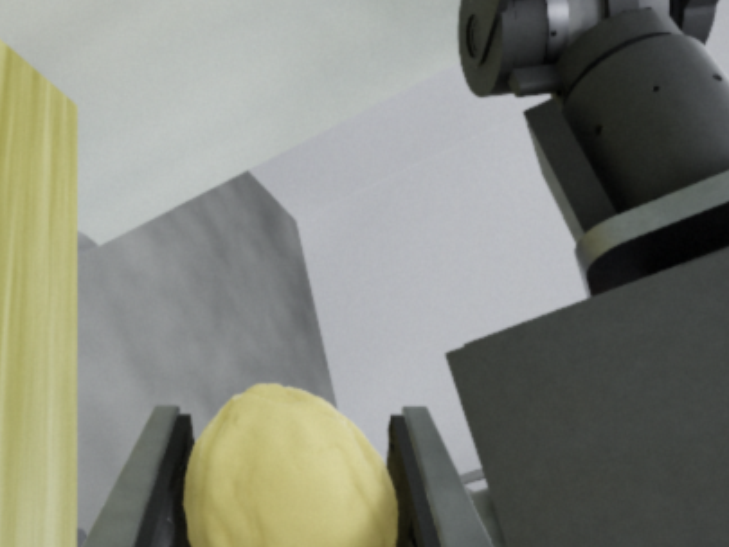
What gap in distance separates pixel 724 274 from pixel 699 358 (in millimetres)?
40

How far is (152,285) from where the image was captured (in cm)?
196.0

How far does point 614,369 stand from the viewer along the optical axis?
0.30 metres

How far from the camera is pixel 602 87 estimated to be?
41.7cm

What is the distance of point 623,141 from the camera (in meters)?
0.40

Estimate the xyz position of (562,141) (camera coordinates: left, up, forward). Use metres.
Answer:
(-0.117, 0.079, 0.414)

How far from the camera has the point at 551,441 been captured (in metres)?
0.29

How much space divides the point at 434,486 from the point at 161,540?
0.118 feet

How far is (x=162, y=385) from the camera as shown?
1800 mm

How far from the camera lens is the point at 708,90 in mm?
390

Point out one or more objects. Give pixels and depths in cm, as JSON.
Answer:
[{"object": "walnut", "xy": [274, 445], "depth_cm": 8.6}]

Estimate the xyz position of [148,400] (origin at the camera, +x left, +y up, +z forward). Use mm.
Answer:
(578, -339, 1709)

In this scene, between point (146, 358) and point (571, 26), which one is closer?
point (571, 26)

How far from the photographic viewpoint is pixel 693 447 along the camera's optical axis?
0.27 m

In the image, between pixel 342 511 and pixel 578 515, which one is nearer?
pixel 342 511

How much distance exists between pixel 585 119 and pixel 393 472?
370mm

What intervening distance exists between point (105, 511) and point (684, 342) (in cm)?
27.1
